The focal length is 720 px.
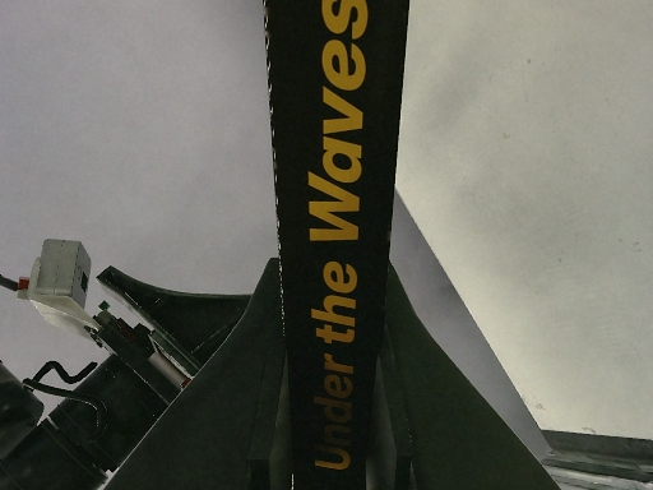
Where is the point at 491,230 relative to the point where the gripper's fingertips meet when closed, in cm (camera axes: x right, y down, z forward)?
(13.4, -2.5, 42.3)

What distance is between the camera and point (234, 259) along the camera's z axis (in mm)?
745

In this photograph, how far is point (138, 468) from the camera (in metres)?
0.107

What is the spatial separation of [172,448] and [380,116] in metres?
0.059

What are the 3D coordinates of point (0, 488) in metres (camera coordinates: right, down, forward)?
(-0.193, 0.144, 0.429)

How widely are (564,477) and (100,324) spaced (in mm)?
501

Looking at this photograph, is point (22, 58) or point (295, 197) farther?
point (22, 58)

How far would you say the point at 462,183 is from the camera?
0.598m

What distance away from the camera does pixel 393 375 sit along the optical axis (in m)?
0.124

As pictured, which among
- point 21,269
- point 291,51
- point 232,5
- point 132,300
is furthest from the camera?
point 232,5

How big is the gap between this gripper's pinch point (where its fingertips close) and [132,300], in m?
0.290

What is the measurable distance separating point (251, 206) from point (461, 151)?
265 millimetres

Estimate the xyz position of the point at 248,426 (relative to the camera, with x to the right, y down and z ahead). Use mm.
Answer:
(-12, 29, 114)

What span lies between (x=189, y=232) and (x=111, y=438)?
1.053 ft

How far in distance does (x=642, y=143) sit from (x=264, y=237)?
43.5 cm

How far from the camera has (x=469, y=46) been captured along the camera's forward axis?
0.493 metres

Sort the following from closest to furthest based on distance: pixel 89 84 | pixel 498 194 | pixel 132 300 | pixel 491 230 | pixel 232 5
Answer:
pixel 132 300 → pixel 498 194 → pixel 491 230 → pixel 89 84 → pixel 232 5

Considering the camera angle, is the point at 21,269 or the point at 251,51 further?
the point at 251,51

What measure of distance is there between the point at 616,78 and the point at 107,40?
55.9 cm

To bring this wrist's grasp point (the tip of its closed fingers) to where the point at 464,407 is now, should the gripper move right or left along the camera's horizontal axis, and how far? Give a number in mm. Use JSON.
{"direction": "right", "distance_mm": 22}

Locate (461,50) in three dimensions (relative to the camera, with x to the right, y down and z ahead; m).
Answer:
(0.094, -0.136, 0.505)

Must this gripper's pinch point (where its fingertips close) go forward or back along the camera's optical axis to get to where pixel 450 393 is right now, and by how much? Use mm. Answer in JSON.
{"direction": "back", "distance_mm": 49}

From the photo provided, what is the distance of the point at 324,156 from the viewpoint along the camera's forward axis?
4.07 inches

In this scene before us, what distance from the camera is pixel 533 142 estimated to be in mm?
481

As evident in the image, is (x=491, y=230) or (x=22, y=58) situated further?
(x=22, y=58)

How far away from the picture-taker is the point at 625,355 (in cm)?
50.8

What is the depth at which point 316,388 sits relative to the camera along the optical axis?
138mm
